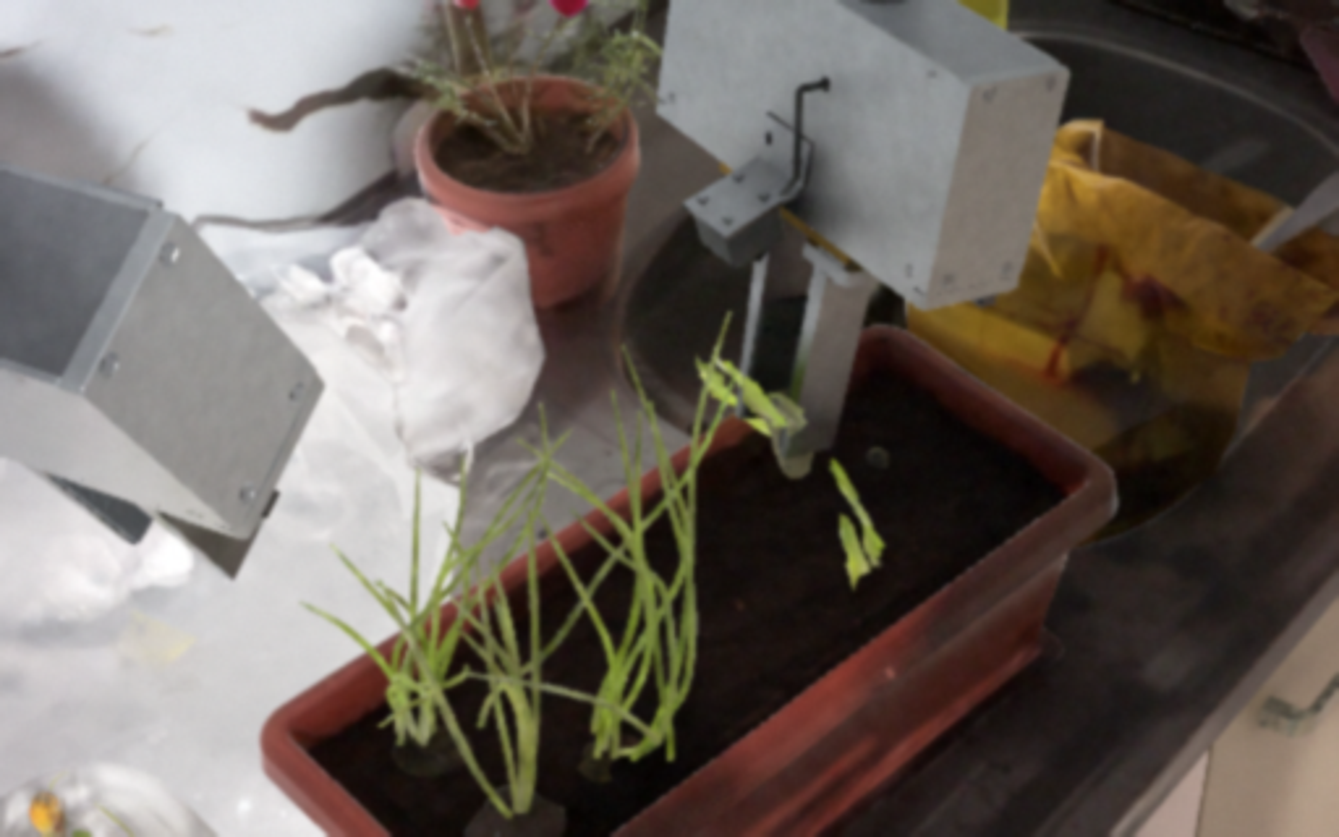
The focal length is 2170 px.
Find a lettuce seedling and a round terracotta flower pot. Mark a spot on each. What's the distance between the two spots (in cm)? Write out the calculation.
Lettuce seedling: at (775, 417), depth: about 82.3 cm
Round terracotta flower pot: at (513, 132), depth: about 110.4 cm
Offset across the image: about 18.8 cm
Depth offset = 110.4 - 82.3 = 28.1 cm
Distance = sqrt(offset across the image^2 + depth offset^2) = sqrt(18.8^2 + 28.1^2) = 33.8 cm
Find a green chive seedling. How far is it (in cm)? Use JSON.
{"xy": [634, 746], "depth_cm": 78.7}
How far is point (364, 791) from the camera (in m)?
0.784
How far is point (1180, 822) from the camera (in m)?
0.976
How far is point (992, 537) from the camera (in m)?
0.859
